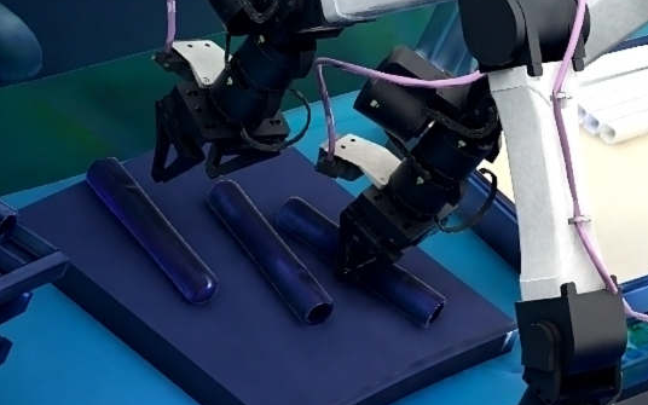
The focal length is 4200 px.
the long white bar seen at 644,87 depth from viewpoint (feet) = 14.6
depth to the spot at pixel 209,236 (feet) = 12.9
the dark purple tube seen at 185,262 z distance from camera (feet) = 12.6
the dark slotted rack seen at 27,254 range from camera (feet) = 11.3
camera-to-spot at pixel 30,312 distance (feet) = 12.4
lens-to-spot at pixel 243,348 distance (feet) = 12.5
